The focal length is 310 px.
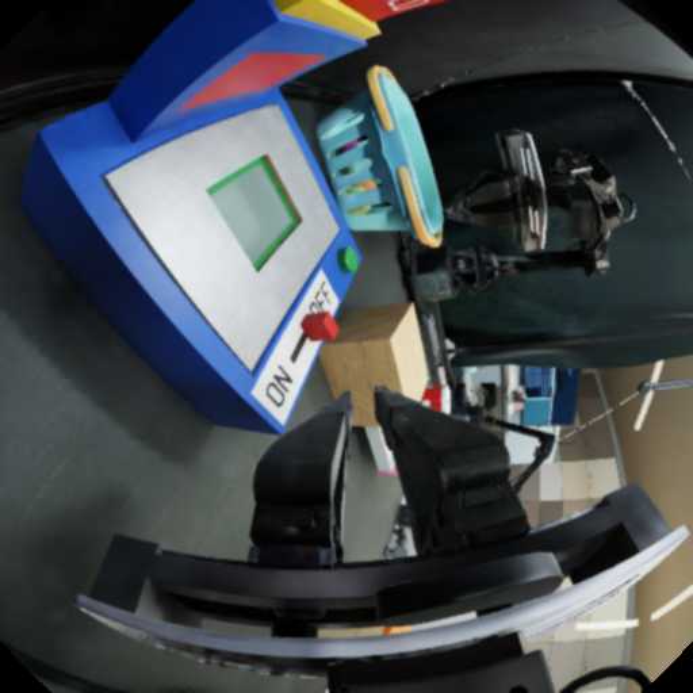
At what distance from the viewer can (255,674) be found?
0.195 meters

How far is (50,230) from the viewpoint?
0.104 meters

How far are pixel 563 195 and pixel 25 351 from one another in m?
0.467

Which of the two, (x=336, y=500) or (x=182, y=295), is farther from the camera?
(x=182, y=295)

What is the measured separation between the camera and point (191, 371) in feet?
0.533

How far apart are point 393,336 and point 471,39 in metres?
0.442

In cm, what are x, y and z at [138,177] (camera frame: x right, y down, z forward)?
(-9.7, -7.8, 10.9)

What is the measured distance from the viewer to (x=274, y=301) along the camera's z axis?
0.195 meters

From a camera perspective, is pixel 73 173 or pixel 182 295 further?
pixel 182 295

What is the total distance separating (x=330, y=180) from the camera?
410 mm

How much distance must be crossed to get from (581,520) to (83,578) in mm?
250

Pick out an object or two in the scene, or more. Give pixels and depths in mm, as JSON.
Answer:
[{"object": "teal basket", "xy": [413, 190], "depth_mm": 341}, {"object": "scanner", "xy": [64, 194], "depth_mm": 83}]

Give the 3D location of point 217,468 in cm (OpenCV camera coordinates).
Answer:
(-10.4, 9.8, 22.4)

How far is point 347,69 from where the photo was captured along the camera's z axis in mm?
326

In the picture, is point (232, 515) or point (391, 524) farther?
point (391, 524)

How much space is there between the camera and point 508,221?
0.304m

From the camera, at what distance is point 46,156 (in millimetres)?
69

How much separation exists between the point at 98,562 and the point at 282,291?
22.4cm
